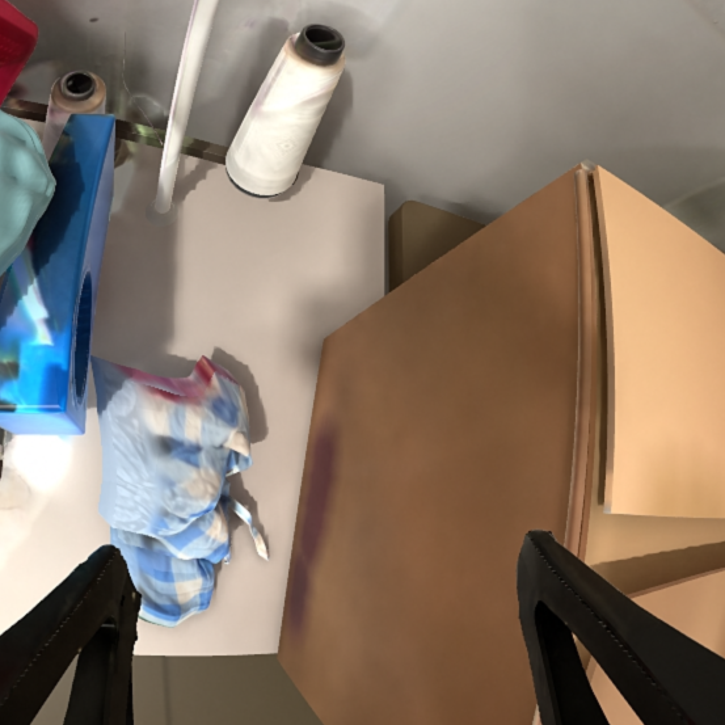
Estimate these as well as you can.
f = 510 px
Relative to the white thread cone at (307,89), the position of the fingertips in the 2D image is lower.
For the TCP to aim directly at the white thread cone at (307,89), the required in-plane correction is 1 cm to the left and 9 cm up.
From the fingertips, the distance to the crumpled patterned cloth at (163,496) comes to 30 cm.
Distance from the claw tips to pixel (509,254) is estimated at 21 cm.
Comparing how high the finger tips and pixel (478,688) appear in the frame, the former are higher.
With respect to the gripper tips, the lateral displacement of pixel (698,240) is 21 cm to the right.
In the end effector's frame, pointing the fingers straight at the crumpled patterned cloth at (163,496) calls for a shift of 12 cm to the left and 18 cm down.
